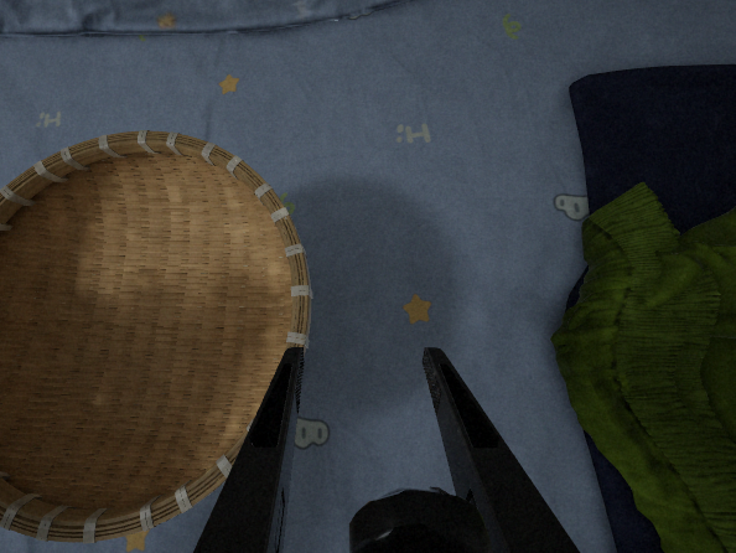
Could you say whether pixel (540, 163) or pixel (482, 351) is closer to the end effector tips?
pixel (482, 351)
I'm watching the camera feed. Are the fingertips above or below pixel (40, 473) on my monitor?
above
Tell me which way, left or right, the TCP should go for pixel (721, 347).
right
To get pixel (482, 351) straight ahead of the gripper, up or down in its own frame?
down
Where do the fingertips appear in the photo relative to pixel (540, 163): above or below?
below
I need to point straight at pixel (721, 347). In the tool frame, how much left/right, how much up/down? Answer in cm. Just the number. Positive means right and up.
(35.3, -11.4)
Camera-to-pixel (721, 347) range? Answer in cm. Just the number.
31.1
